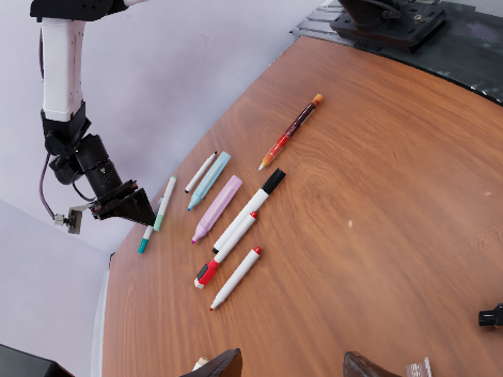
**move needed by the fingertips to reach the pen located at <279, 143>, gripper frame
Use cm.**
left: 1.0, up: 1.4 and forward: 27.9

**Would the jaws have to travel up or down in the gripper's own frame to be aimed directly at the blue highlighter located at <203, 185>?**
down

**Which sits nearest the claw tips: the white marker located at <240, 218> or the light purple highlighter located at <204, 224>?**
white marker

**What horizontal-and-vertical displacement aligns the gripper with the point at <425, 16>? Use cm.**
right: 15.1 and up: 18.1

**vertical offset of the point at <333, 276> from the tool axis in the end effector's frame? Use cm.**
down: 4.1

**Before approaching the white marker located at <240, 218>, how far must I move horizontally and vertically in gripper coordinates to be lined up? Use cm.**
left: 5.3 and down: 5.4

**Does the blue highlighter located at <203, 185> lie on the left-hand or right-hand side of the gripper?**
left

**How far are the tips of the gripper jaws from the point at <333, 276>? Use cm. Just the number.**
11.3

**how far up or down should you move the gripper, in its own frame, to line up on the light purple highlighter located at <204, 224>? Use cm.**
down: 8.4

